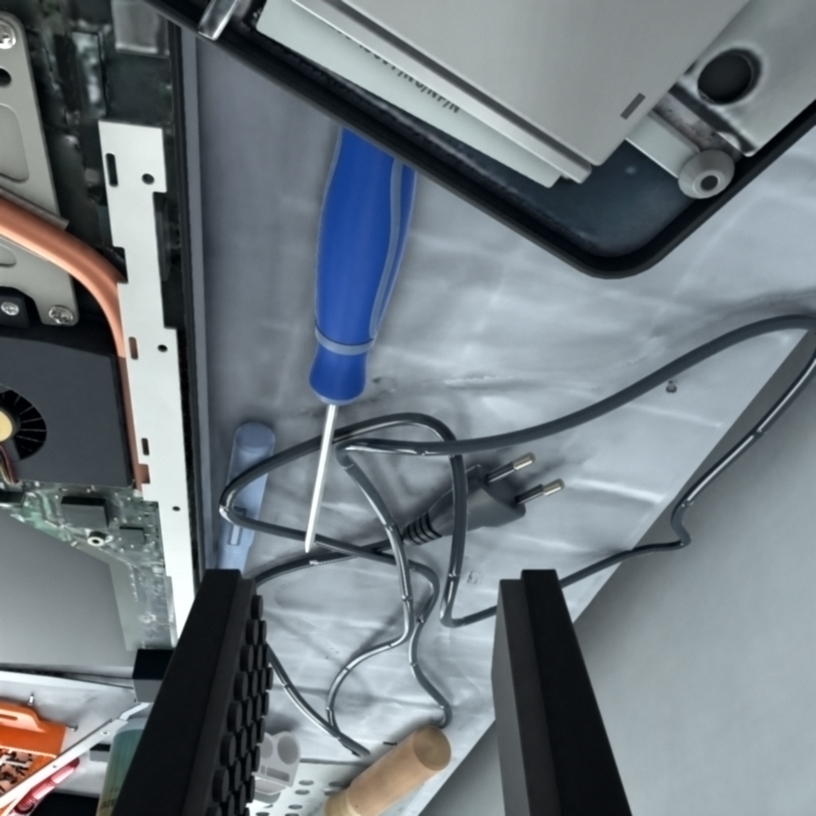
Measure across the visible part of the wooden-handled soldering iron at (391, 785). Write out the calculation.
Actual size ≈ 2.4 cm
Edge pixels: (374, 763), (401, 798)
Apparent size = sqrt((401 - 374)^2 + (798 - 763)^2) = 44 px
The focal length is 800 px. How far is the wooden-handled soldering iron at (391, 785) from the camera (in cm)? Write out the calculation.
Distance = focal length * actual size / apparent size = 800 * 2.4 / 44 = 43.6 cm
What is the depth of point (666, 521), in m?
0.397
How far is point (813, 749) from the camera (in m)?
0.283
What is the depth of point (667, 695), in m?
0.374
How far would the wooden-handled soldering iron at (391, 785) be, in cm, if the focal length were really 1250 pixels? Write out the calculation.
Distance = focal length * actual size / apparent size = 1250 * 2.4 / 44 = 68.2 cm
